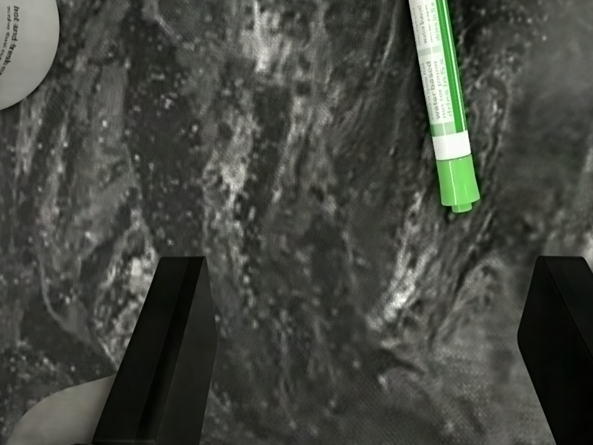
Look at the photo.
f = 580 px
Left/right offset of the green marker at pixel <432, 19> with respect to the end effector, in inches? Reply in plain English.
The horizontal offset in the image from the tool tip to the green marker at pixel <432, 19> is 1.7 in right.
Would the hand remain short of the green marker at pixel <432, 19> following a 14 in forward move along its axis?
no
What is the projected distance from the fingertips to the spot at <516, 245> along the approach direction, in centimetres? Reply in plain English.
To be level with the spot at <516, 245>, the gripper must still advance 16.0 cm.
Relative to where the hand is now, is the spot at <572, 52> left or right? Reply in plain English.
The spot at <572, 52> is positioned to the gripper's right.
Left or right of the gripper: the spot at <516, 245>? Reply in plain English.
To line up with the spot at <516, 245>, the gripper must shift right.
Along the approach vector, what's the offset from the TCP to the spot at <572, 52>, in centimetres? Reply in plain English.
For the fingertips to be even with the spot at <572, 52>, the arm must advance 19.8 cm.
